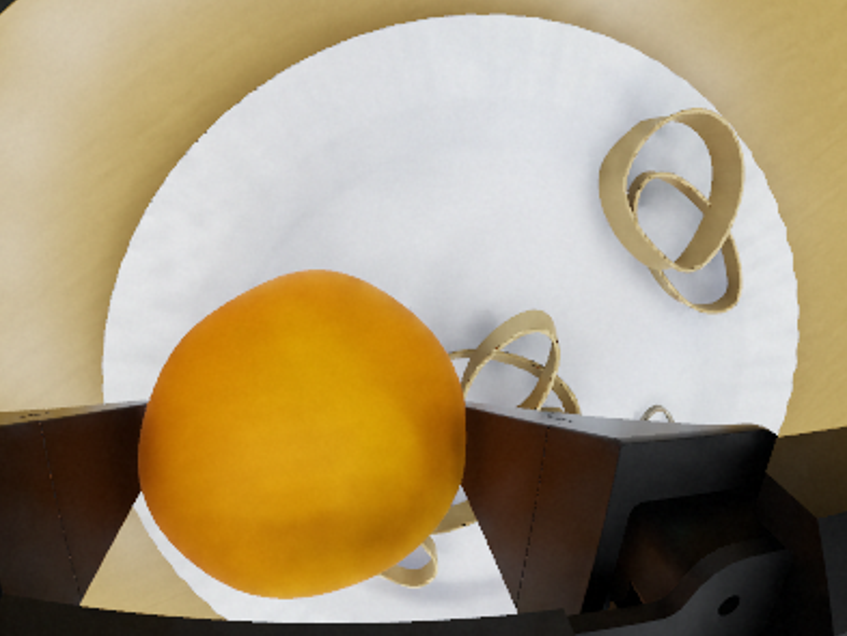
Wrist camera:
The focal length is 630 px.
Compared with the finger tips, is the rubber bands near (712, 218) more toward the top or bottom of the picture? Top
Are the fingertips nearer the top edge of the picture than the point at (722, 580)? Yes
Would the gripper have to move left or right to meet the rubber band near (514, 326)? Right
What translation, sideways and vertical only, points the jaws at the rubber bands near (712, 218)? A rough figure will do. Right by 11 cm, up by 5 cm
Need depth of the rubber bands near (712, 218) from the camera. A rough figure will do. About 15 cm
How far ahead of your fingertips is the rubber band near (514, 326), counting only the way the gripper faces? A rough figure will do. About 2 cm
